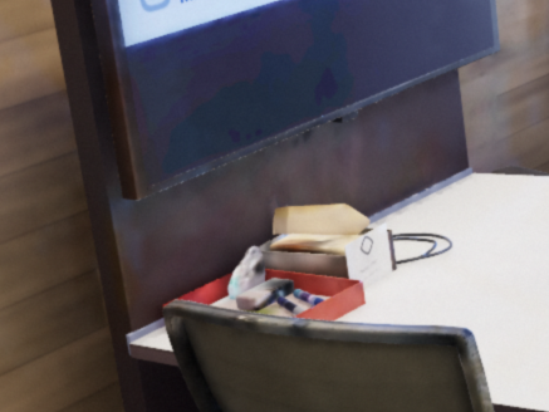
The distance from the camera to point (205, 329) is 2.07 m.
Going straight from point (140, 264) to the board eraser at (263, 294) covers 0.24 m.
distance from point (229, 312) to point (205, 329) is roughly 0.10 m
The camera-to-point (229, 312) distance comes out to 1.99 m.
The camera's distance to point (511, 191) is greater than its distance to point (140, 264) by 0.63 m.
